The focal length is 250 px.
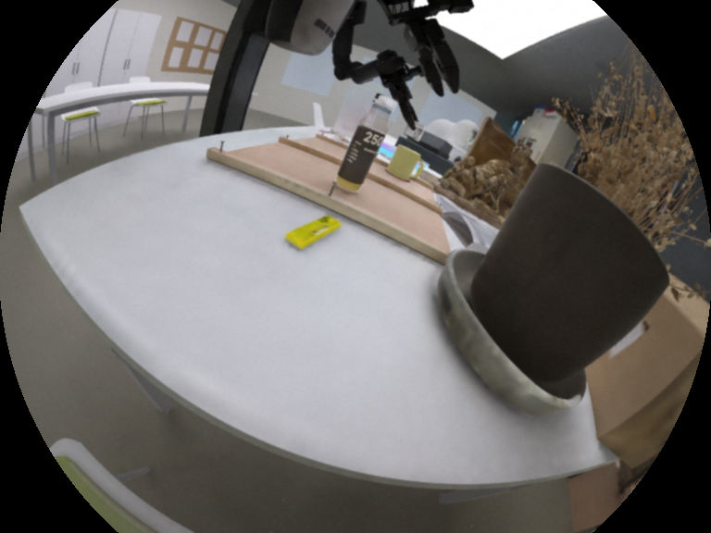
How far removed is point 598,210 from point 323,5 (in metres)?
0.759

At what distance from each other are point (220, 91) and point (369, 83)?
0.768 metres

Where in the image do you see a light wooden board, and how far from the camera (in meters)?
(301, 173), 0.428 meters

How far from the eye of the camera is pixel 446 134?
6.738 ft

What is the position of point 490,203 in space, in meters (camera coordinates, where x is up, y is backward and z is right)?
(0.245, -0.833, 0.521)

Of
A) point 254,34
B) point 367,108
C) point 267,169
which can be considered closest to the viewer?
point 267,169

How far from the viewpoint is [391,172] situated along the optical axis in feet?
2.386

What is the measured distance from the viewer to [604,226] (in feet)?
0.404

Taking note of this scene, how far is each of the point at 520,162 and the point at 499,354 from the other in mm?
936

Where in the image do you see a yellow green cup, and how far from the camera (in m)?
(404, 154), 0.685 m

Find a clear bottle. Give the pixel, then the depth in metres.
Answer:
(357, 156), 0.398 metres

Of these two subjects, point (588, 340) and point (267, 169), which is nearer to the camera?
point (588, 340)

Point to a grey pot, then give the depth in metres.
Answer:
(545,300), 0.173 metres

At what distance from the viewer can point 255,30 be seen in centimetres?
45.3

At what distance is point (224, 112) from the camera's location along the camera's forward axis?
2.067 feet

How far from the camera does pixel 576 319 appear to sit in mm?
151

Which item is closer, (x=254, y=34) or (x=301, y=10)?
(x=301, y=10)

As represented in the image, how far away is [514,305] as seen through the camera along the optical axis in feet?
0.666

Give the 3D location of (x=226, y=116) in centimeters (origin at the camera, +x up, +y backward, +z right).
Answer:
(51.2, -64.7, -43.9)

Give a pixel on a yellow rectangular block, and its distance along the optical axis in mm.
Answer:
[306, 232], 265 mm

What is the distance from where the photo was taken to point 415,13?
0.859ft

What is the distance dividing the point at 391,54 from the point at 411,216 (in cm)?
66.3
